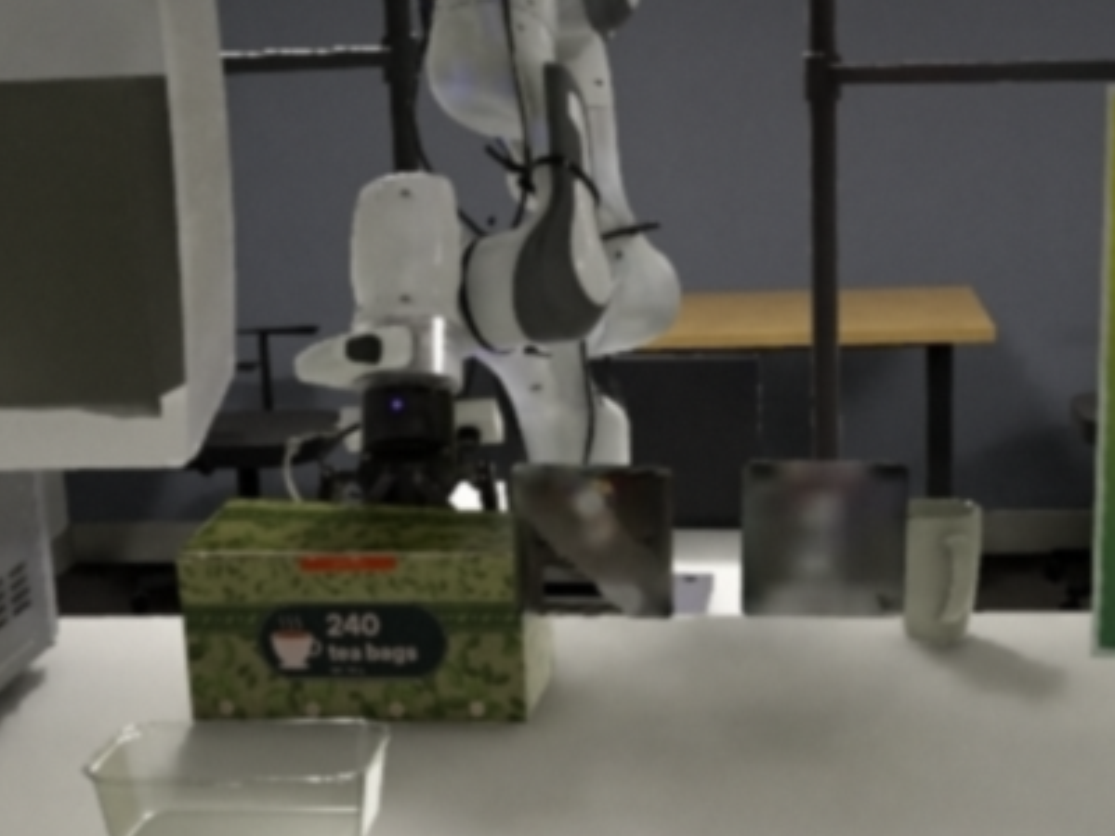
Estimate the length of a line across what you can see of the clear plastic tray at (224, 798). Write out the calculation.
Physical size ≈ 16.8 cm
Edges: (95, 788), (379, 788)
Size in pixels = 379 - 95 = 284 px
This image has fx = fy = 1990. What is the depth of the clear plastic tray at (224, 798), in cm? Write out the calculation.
Depth = focal length * physical size / size in pixels = 1990 * 16.8 / 284 = 117.7 cm
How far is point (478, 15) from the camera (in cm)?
171.3
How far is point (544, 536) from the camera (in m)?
1.067
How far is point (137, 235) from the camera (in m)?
1.061
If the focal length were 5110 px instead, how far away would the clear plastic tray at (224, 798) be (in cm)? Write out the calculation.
Depth = focal length * physical size / size in pixels = 5110 * 16.8 / 284 = 302.3 cm
